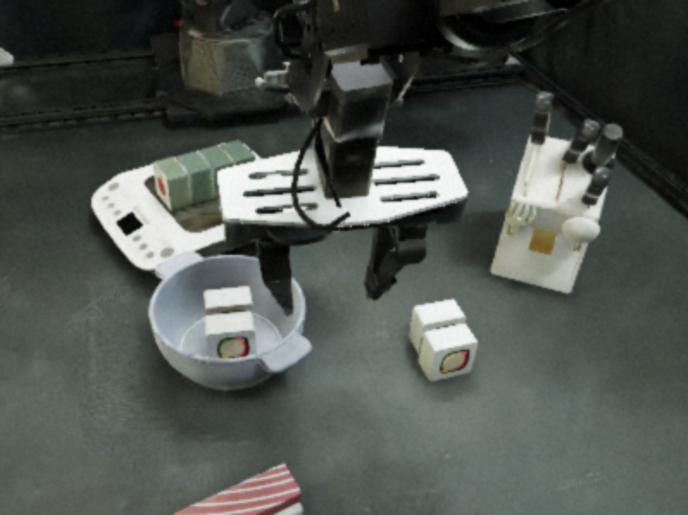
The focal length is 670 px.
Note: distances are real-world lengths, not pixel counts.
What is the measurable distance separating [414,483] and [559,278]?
9.93 inches

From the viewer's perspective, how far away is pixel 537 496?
461mm

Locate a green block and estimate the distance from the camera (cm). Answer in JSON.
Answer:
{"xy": [171, 195], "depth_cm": 62.3}

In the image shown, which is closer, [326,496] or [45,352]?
[326,496]

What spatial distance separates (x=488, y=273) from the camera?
0.646 meters

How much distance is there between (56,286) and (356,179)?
34.4 cm

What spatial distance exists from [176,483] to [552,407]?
28.8cm

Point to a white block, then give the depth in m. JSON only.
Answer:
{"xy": [438, 317], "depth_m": 0.539}

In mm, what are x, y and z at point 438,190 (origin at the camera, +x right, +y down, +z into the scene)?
(58, -41, 414)

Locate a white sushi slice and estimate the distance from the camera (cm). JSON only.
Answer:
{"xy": [438, 352], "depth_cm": 51.4}

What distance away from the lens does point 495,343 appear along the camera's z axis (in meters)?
0.573

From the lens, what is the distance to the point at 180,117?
818 millimetres

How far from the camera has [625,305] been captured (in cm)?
62.1

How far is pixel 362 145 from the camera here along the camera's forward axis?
37.1 centimetres

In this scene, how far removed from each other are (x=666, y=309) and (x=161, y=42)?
2.511 ft

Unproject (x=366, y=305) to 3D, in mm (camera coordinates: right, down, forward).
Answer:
(20, 43, 600)

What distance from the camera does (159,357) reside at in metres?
0.537

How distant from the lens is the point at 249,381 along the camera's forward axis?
0.491 meters

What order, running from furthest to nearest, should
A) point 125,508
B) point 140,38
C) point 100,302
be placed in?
point 140,38, point 100,302, point 125,508

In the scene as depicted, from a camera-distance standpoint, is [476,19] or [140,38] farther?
[140,38]
